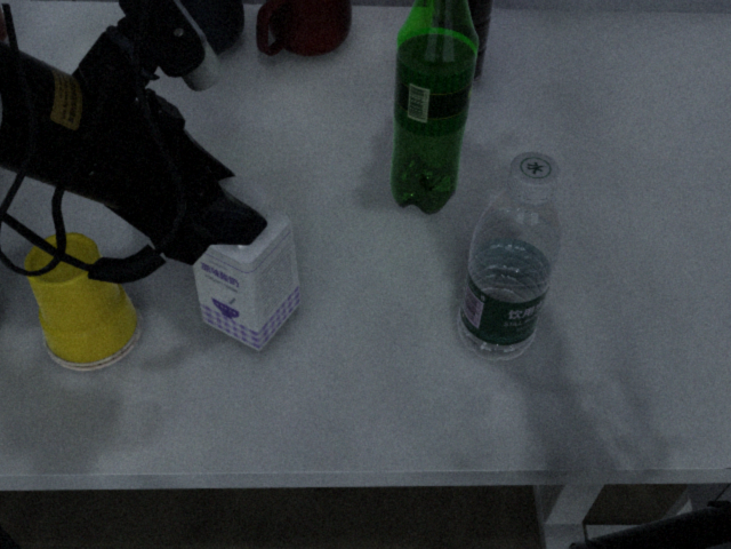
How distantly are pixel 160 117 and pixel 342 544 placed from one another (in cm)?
98.7

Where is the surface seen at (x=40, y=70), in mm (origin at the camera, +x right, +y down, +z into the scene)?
(-156, -98, 372)

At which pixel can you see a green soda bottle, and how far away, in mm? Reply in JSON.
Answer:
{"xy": [433, 41], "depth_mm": 548}

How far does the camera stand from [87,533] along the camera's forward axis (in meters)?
1.261

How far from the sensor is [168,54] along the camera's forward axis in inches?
15.04

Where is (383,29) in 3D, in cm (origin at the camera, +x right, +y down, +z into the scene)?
(2.0, -27.6, 86.8)

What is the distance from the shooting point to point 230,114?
77.0 cm

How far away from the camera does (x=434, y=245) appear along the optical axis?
0.665 metres

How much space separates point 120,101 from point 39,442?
0.278 m

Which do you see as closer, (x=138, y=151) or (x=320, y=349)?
(x=138, y=151)

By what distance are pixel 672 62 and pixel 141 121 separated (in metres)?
0.643

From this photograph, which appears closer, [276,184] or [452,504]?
[276,184]

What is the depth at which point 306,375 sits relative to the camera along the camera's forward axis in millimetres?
581

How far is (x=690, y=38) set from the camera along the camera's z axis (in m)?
0.868

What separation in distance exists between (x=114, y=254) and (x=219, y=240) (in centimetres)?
21.0

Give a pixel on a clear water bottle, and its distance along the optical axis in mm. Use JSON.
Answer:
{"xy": [488, 310], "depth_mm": 541}

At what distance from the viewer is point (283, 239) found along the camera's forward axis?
0.532 metres

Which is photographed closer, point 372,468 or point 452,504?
point 372,468

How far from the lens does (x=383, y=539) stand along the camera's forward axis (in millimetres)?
1259
